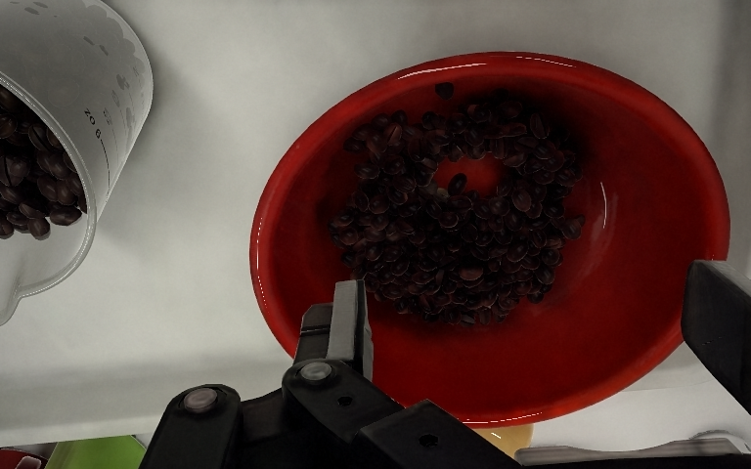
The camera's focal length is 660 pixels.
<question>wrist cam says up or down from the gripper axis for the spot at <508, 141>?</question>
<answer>up</answer>
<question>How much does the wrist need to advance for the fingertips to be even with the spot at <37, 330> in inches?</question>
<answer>approximately 6 inches</answer>
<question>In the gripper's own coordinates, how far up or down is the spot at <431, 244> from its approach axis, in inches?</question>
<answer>down 1 inch</answer>
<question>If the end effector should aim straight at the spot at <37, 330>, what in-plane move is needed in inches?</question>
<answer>left 8 inches, then down 4 inches</answer>
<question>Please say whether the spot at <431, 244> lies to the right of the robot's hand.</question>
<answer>no</answer>
